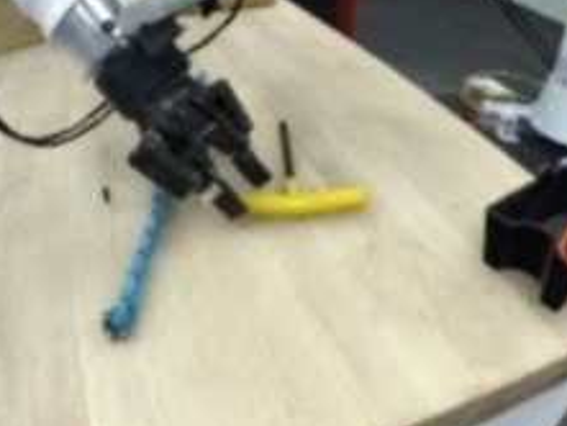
Please tell me whether the surface at column 134, row 201 or the blue rope at column 124, row 311 is farther from the camera.
1. the surface at column 134, row 201 2. the blue rope at column 124, row 311

1.

What's farther from the viewpoint: the surface at column 393, row 252 or the surface at column 388, row 386?
1. the surface at column 388, row 386 2. the surface at column 393, row 252

2.

What's the straight distance from the surface at column 393, row 252 over to the black bin at column 527, row 209?
1. 13.0 centimetres 2. 6.2 centimetres

1.

Is the camera more than 30 centimetres away from the black bin at column 527, row 209?
1. Yes 2. No

1.

Can you estimate how far the blue rope at column 124, row 311 is from the surface at column 388, row 386?
1. 33.8 centimetres 2. 19.7 centimetres

2.

Of the two, the surface at column 75, row 175 and the surface at column 134, row 42, which is closest to the camera?
1. the surface at column 75, row 175 2. the surface at column 134, row 42

2.

What's the distance to the surface at column 34, row 286 from the camera position?
1. 67.0 centimetres 2. 109.9 centimetres 3. 40.8 centimetres 4. 180.2 centimetres

3.

what is distance between the surface at column 75, row 175 and the surface at column 134, row 201
1. 10.1 centimetres 2. 14.6 centimetres

1.

